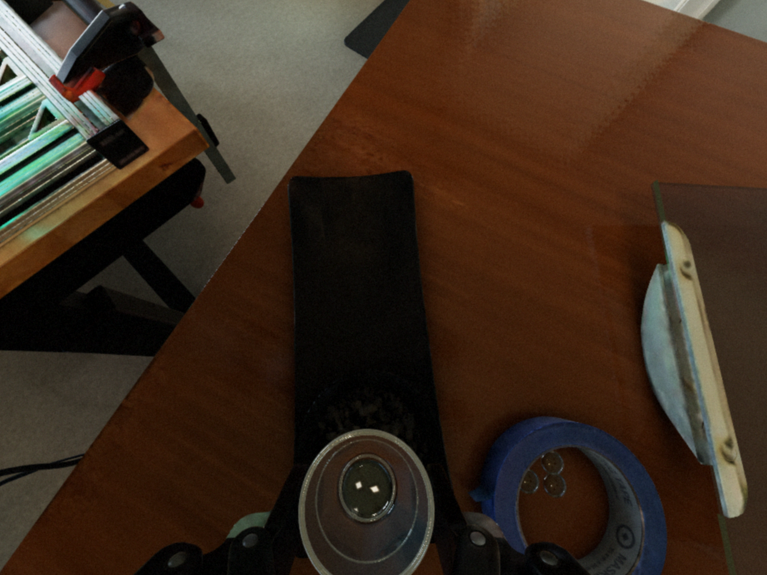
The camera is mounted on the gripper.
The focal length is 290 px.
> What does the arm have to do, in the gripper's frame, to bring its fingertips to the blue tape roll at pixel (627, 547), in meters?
right by 0.164, down by 0.073, forward by 0.045
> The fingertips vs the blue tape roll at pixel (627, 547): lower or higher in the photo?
higher
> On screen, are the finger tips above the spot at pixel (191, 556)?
yes
